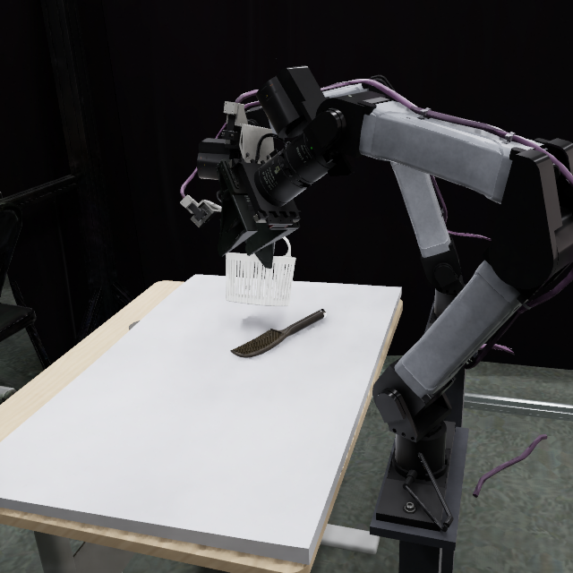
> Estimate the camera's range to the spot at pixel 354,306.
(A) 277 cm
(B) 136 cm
(B) 136 cm
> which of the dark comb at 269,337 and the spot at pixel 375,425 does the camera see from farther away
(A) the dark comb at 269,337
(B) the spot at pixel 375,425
(B) the spot at pixel 375,425
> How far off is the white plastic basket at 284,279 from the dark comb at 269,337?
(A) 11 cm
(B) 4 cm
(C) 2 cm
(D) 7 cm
(A) 11 cm
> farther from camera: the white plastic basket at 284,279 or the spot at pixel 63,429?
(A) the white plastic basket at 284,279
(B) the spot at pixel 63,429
(A) the white plastic basket at 284,279
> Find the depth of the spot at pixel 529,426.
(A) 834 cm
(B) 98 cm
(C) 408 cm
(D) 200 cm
(D) 200 cm
